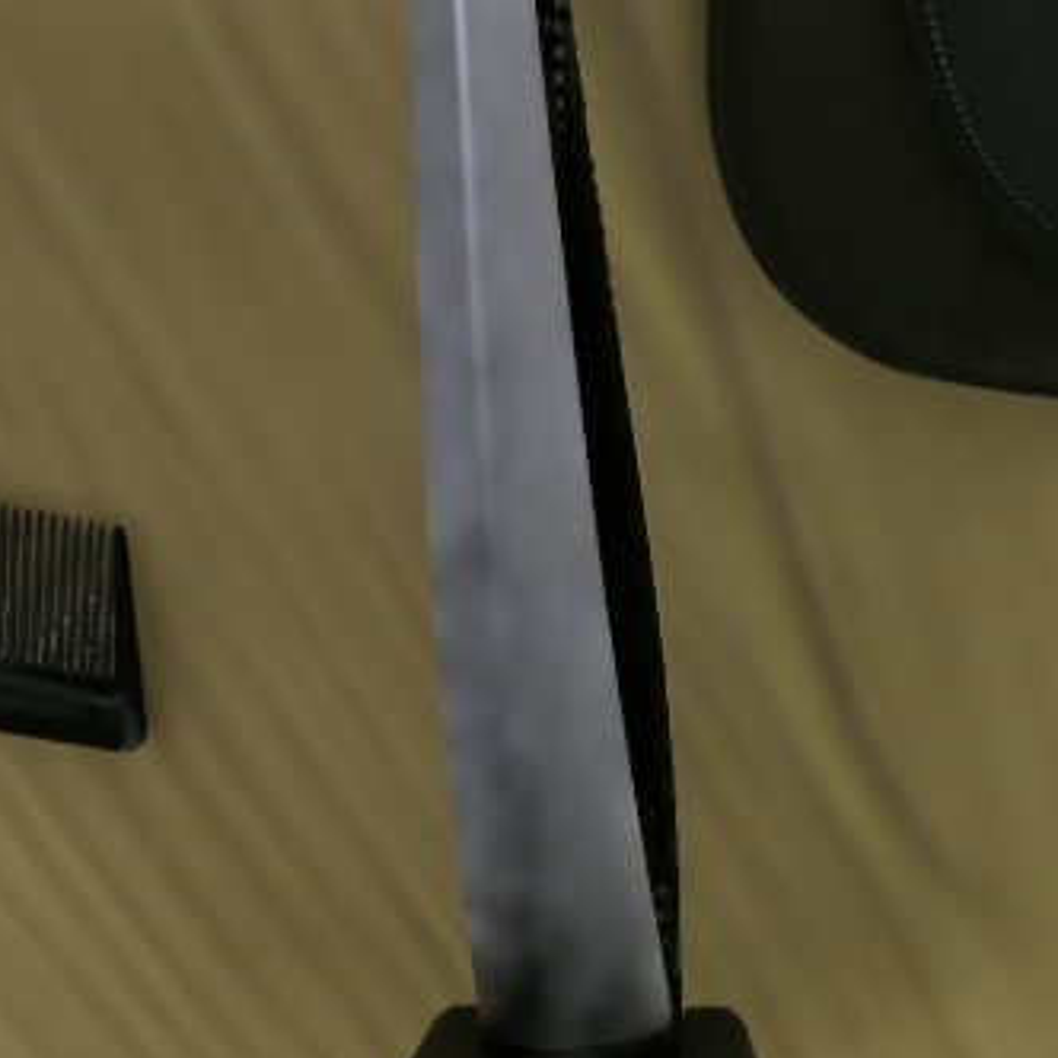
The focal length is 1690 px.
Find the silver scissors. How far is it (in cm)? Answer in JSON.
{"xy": [514, 259], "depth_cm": 6.8}
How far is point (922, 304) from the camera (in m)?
0.139
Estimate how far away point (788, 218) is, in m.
0.134
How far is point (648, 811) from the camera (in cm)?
8.6
